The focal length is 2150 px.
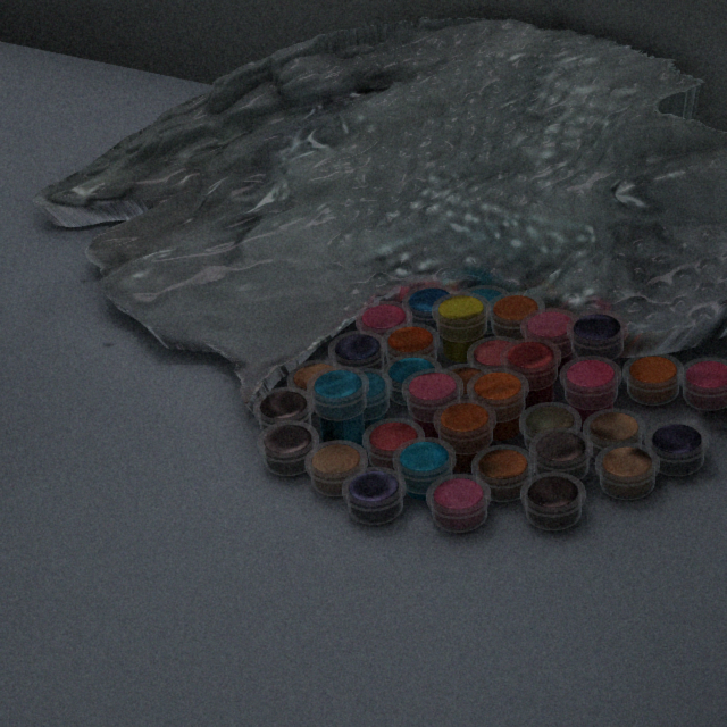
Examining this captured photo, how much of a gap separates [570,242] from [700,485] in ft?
0.484

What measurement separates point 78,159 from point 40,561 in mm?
322

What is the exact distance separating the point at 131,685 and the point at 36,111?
0.460 metres

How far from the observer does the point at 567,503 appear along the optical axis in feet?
2.712

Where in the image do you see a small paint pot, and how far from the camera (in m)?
(514, 392), 0.871 m

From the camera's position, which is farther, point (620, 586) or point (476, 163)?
point (476, 163)

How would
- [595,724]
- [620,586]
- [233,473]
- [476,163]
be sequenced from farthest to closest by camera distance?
1. [476,163]
2. [233,473]
3. [620,586]
4. [595,724]

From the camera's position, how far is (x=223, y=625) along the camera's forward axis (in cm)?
80.4

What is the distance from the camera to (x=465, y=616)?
79.7cm

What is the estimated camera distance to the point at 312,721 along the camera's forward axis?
2.486 feet

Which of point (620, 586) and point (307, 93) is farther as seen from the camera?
point (307, 93)

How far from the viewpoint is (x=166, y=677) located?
783mm

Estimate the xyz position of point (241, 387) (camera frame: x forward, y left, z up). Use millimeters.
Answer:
(904, 51, -10)

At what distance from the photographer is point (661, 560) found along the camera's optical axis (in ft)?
2.669

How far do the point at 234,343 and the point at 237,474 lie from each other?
8.0 cm

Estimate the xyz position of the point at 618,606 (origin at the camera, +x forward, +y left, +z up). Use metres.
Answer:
(0.795, -0.094, -0.090)

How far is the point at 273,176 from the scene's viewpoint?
101.6cm

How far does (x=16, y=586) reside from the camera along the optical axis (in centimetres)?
83.2
